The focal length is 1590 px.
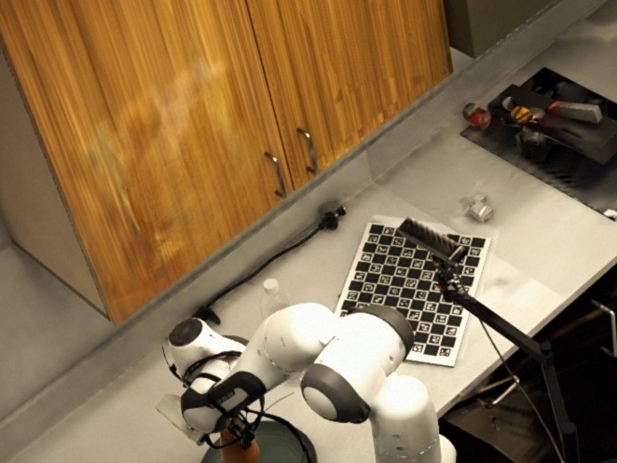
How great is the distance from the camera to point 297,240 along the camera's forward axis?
3.751 m

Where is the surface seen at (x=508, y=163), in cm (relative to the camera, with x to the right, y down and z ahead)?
(48.0, -16.3, 380.9)

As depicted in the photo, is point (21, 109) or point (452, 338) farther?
point (452, 338)

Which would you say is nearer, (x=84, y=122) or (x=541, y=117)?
(x=84, y=122)

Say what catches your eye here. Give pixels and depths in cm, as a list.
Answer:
- small blocks (487,211): 367.0 cm
- black elongated block (596,140): 360.8 cm
- cupboard door (171,72): 276.6 cm

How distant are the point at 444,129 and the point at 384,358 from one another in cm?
148.2

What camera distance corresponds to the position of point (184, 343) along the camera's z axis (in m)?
2.879

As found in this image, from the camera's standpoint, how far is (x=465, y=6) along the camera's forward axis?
3.141m

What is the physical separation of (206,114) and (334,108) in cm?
33.1

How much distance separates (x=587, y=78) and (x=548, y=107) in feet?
0.971

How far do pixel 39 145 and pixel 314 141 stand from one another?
0.637 m

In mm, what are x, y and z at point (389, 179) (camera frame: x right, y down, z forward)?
(195, -126, 3845)

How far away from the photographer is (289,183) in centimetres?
311.1

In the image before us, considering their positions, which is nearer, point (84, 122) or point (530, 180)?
point (84, 122)

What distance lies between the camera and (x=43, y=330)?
334.3 cm

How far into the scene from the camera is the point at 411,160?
12.723ft

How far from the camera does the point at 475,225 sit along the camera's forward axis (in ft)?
12.074

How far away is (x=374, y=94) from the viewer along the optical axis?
10.387ft
